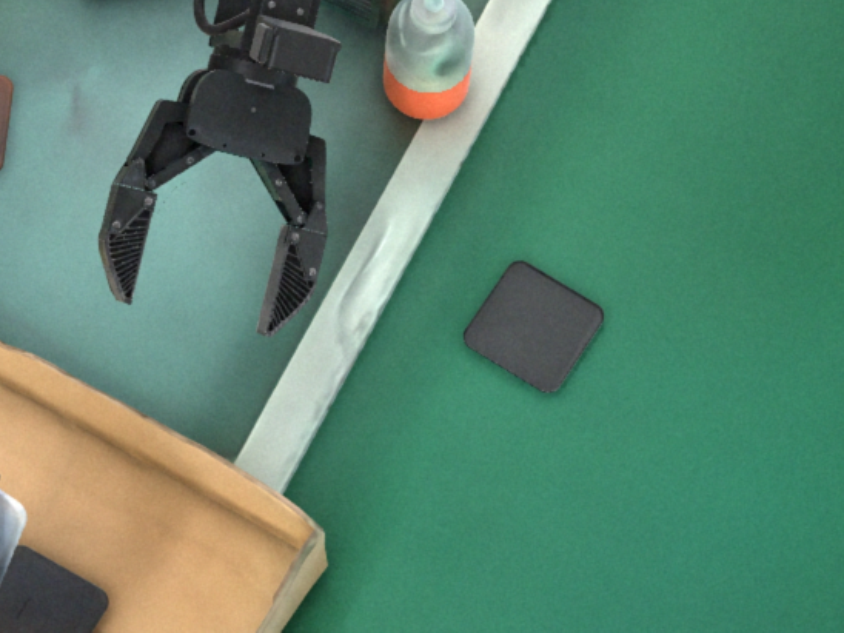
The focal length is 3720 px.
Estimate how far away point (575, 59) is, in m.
2.587
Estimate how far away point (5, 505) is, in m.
2.233
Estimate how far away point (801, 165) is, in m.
2.564
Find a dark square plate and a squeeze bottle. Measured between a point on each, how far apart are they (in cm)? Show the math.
Dark square plate: pixel (535, 308), depth ≈ 250.8 cm
Squeeze bottle: pixel (425, 66), depth ≈ 247.9 cm
Difference in the image plane ≈ 17.8 cm
Depth difference = 250.8 − 247.9 = 2.9 cm
Total distance = √(difference in the image plane² + depth difference²) = √(17.8² + 2.9²) = 18.0 cm
